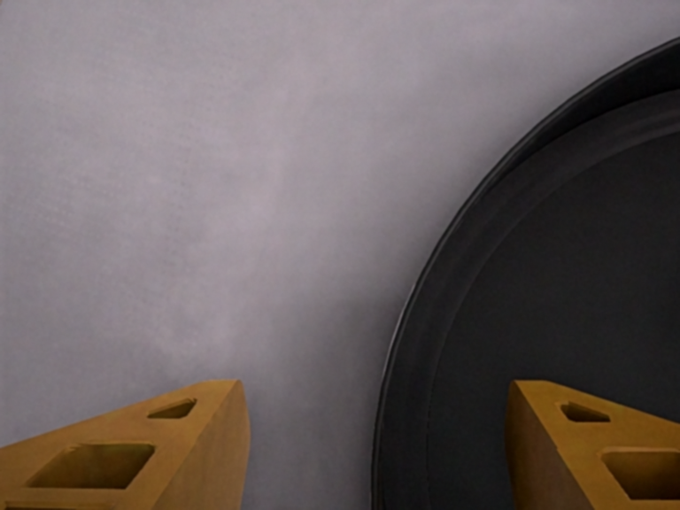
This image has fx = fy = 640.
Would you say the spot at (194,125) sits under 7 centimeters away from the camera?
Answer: nope
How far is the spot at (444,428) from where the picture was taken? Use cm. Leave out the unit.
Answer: 12.4
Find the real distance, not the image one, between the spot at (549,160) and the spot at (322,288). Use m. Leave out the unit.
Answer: 0.053
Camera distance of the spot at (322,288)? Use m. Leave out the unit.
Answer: 0.133
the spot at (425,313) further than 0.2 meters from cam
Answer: nope
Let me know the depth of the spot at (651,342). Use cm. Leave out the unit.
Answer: 12.3
